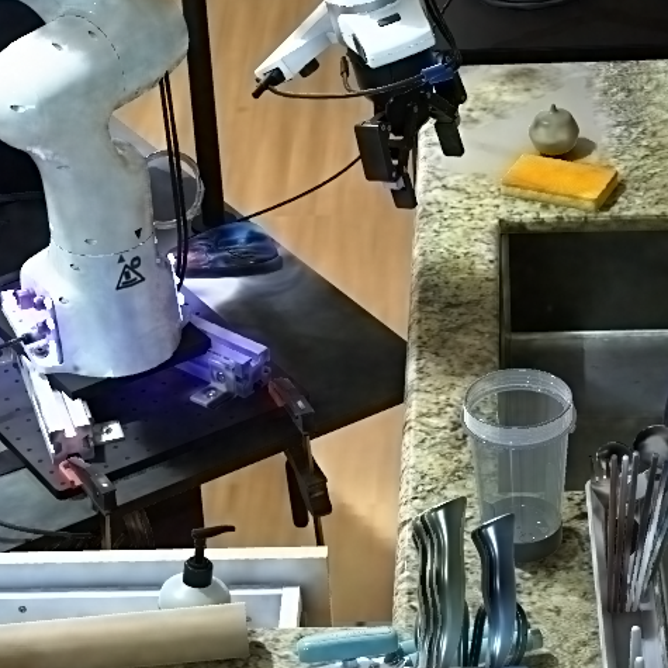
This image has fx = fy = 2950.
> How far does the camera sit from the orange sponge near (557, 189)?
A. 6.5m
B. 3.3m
B
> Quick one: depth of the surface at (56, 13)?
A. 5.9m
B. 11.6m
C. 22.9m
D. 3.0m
D
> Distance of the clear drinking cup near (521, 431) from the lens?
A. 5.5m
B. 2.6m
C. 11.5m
B
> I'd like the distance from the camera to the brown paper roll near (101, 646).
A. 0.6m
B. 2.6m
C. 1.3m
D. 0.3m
B
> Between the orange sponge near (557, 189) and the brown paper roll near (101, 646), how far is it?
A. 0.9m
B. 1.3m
A
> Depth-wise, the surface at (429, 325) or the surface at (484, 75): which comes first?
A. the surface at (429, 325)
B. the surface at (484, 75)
A
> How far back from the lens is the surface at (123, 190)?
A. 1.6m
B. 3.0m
B
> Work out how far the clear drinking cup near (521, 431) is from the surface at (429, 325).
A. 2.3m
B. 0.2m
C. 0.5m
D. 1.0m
C
